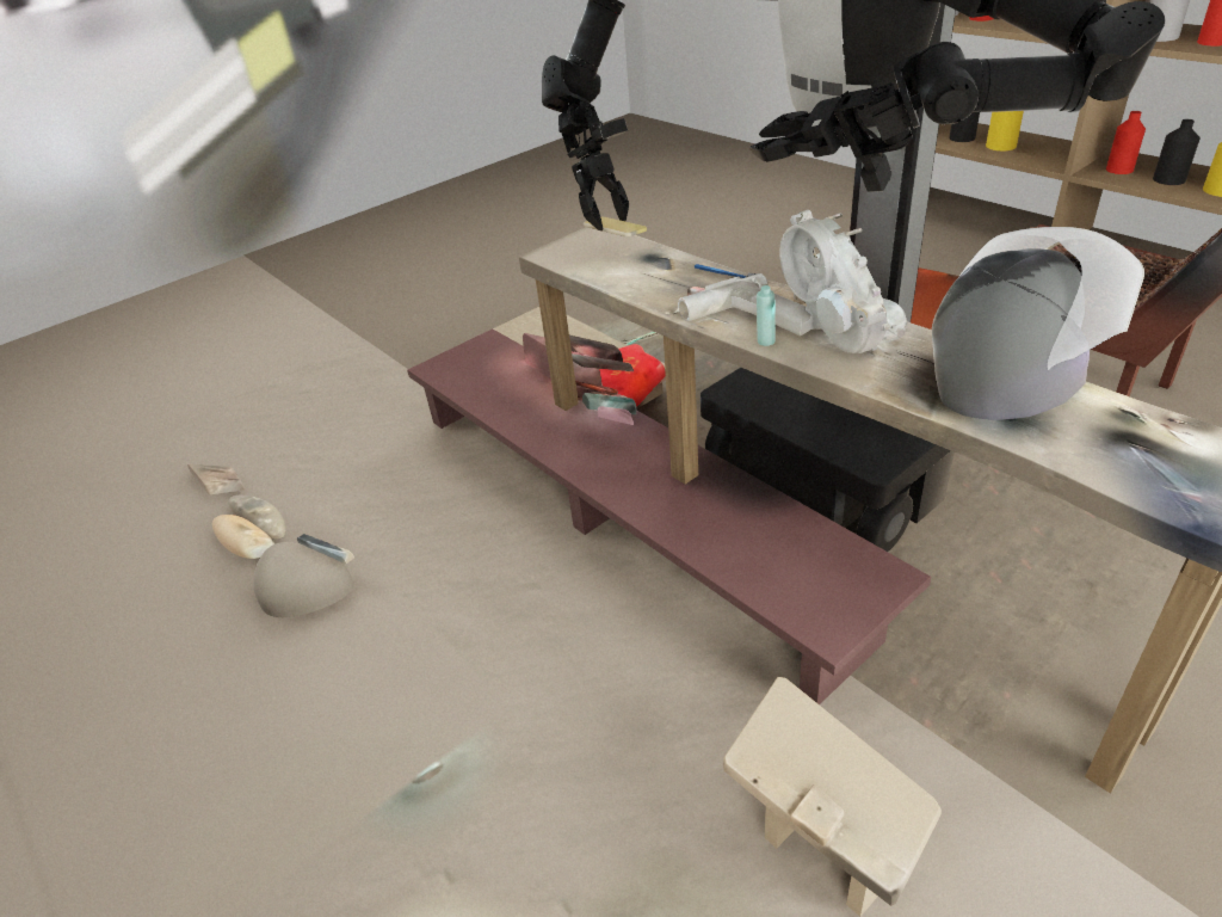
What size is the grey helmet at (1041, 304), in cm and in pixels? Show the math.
Real size ≈ 36.6 cm
Edge pixels: (956, 412), (1098, 233)
Size in pixels = √((1098 - 956)² + (412 - 233)²) = 228 px
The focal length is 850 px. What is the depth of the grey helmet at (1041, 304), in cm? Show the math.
Depth = focal length × real size / size in pixels = 850 × 36.6 / 228 = 136.4 cm
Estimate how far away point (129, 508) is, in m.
2.60
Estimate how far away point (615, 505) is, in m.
2.11
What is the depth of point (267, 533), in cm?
242.4
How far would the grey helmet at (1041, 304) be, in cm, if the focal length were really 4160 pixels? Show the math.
Depth = focal length × real size / size in pixels = 4160 × 36.6 / 228 = 667.8 cm
